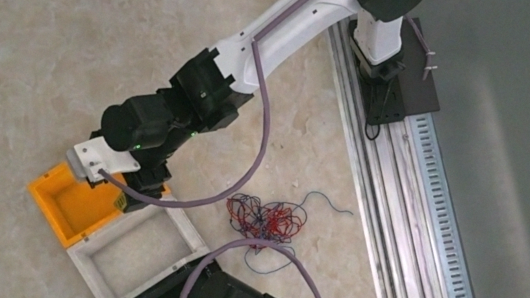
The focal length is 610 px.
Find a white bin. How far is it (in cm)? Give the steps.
Position in the image: (129, 266)
Endpoints: (85, 281), (188, 219)
Size in the image = √((188 - 85)² + (281 - 219)²) = 120 px
Actual size ≈ 18.4 cm
Depth = focal length · actual size / size in the image = 610 · 18.4 / 120 = 93.5 cm
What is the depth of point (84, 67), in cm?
107.3
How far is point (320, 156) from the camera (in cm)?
107.1
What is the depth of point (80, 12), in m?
1.09
